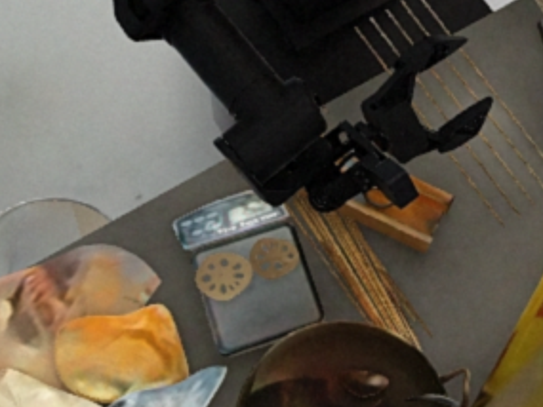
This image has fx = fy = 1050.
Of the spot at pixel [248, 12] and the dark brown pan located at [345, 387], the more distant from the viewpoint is the spot at pixel [248, 12].
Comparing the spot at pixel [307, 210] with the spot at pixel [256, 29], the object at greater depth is the spot at pixel [256, 29].
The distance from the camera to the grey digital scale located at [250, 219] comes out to 4.9 feet.
